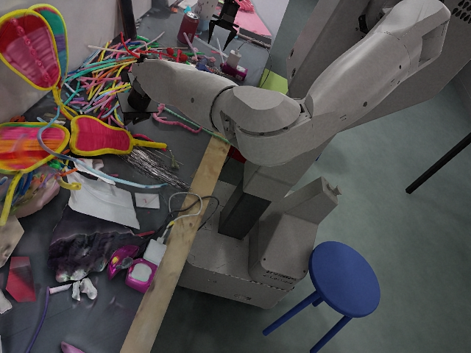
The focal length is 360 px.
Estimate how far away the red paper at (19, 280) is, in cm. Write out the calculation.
Physical span ≈ 9.1 cm
Edge pixels: (18, 256), (21, 302)
Span in the image = sqrt((21 - 18)^2 + (302 - 256)^2) = 46 px
Depth = focal length * physical span / span in the image = 360 * 9.1 / 46 = 71.2 cm
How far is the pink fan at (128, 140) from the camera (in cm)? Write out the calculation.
Physical span ≈ 26.0 cm
Edge pixels: (71, 133), (168, 146)
Span in the image = sqrt((168 - 71)^2 + (146 - 133)^2) = 98 px
Depth = focal length * physical span / span in the image = 360 * 26.0 / 98 = 95.5 cm
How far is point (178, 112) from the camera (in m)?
1.214
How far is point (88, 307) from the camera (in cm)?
71.3
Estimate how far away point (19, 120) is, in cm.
91.1
